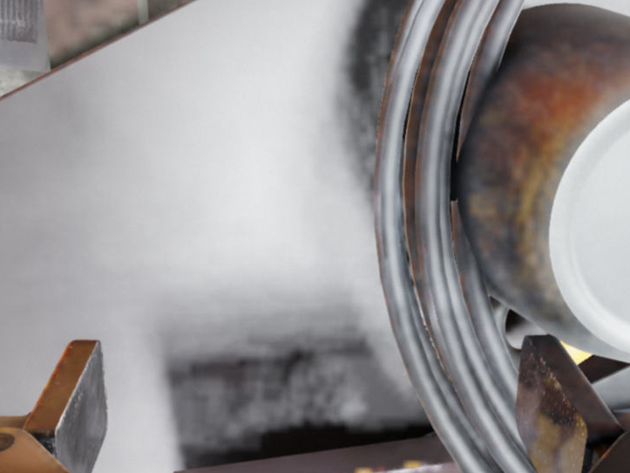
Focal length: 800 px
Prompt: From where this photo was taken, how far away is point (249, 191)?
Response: Along the camera's viewing axis, point (249, 191) is 216 mm out.

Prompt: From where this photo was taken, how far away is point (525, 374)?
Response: From where the picture was taken, point (525, 374) is about 163 mm away.

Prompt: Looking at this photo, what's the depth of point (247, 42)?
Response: The estimated depth of point (247, 42) from the camera is 206 mm.

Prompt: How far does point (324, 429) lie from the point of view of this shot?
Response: The camera is separated from point (324, 429) by 237 mm.

